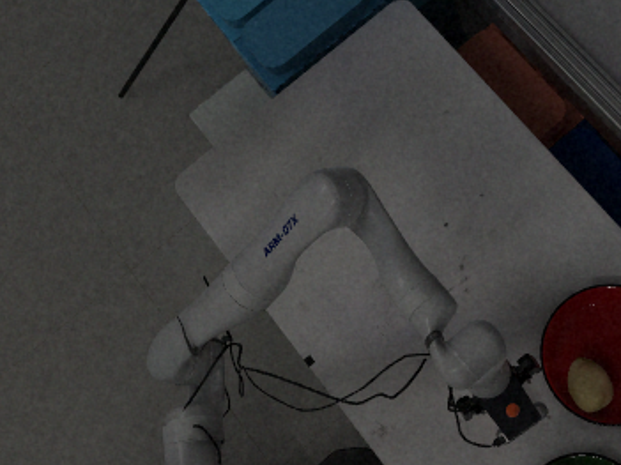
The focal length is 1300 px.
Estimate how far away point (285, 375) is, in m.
2.93
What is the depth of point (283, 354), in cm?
294.8
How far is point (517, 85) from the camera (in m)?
2.70
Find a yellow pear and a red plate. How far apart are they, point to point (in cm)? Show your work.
Yellow pear: pixel (582, 373), depth: about 221.5 cm
Red plate: pixel (598, 312), depth: about 230.4 cm
Gap across the image: about 10.1 cm
Depth gap = 230.4 - 221.5 = 8.9 cm
Straight-line distance = sqrt(gap across the image^2 + depth gap^2) = sqrt(10.1^2 + 8.9^2) = 13.5 cm
